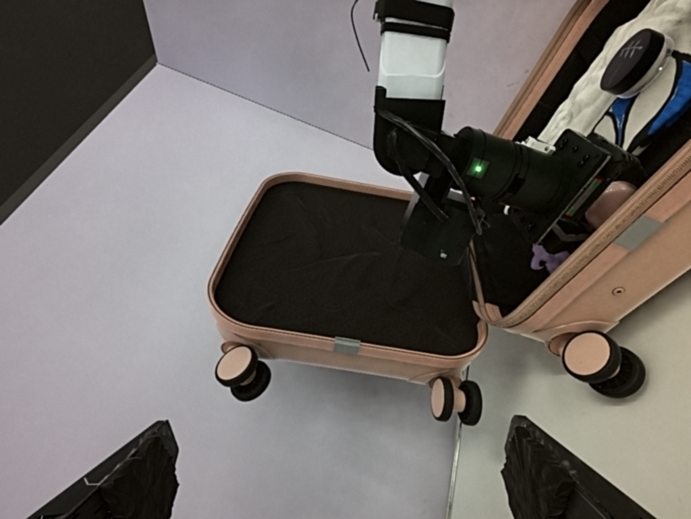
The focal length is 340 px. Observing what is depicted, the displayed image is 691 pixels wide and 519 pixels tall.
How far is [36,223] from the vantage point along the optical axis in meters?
0.653

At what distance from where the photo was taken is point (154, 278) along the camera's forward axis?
2.162 feet

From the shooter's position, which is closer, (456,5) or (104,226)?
(456,5)

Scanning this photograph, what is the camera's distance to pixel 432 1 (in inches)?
10.35

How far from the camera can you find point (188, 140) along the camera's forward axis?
80.8 cm

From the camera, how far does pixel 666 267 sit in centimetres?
30.9

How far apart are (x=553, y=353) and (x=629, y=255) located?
0.157 metres

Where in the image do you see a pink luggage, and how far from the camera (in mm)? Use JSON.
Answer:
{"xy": [289, 290], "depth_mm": 521}

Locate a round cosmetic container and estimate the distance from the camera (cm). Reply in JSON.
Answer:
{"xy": [644, 82], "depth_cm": 34.9}

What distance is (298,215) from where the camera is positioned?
0.663m

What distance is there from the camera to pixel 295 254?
585 mm

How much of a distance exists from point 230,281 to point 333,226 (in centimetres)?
23.6

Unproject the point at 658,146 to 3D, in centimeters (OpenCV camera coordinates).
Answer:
(32.6, -11.8, 35.9)

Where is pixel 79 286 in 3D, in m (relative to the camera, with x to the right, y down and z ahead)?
(-0.482, 0.048, 0.623)

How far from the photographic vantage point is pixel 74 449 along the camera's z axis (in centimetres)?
52.6

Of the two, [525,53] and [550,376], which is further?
[525,53]

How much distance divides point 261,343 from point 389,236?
0.332 metres

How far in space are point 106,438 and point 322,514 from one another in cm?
36.2

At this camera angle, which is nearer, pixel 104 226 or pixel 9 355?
pixel 9 355
